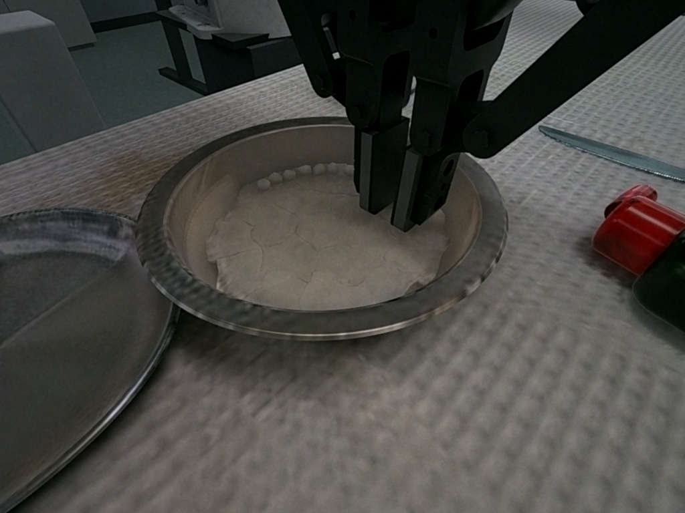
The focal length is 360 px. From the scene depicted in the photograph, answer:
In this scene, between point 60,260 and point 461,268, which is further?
point 60,260

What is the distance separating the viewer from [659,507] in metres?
0.098

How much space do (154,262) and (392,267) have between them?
0.269ft

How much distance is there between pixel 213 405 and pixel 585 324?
0.461 ft

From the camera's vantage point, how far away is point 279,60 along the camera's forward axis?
0.435 m

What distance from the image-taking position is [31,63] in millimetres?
367

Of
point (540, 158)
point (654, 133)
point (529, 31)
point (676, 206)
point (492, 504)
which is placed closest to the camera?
point (492, 504)

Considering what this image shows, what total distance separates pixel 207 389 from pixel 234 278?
40 millimetres

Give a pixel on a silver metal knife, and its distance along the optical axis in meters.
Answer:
(573, 142), 0.238 meters

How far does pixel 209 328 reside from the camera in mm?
138

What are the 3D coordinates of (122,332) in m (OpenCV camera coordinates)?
(-0.084, 0.029, 0.136)

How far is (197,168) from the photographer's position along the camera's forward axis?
0.499ft

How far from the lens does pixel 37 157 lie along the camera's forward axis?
9.02 inches

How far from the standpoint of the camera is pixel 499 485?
0.101 meters

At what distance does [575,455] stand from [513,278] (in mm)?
70

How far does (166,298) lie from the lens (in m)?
0.139

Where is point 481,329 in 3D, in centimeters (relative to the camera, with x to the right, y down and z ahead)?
(5.4, 2.8, 13.8)

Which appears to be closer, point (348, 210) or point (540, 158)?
point (348, 210)
